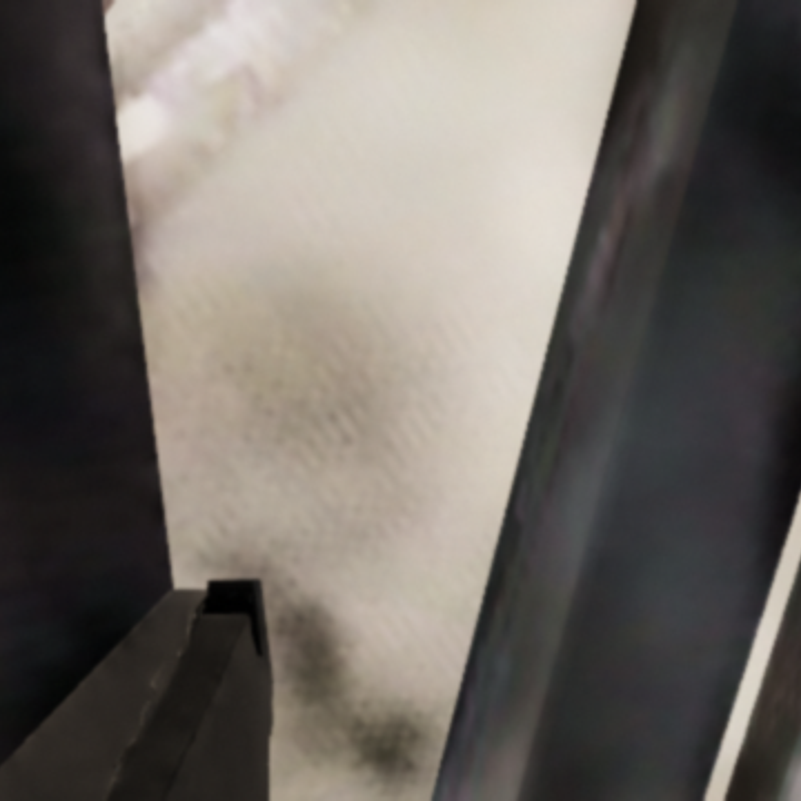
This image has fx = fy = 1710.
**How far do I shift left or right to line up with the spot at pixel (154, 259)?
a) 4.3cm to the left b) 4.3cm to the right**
a

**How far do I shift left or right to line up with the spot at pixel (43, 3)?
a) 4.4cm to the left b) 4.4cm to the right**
a

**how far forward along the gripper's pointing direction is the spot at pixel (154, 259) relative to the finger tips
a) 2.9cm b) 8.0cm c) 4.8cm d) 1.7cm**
b

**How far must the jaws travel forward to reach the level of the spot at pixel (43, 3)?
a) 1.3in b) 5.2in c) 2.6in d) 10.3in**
c

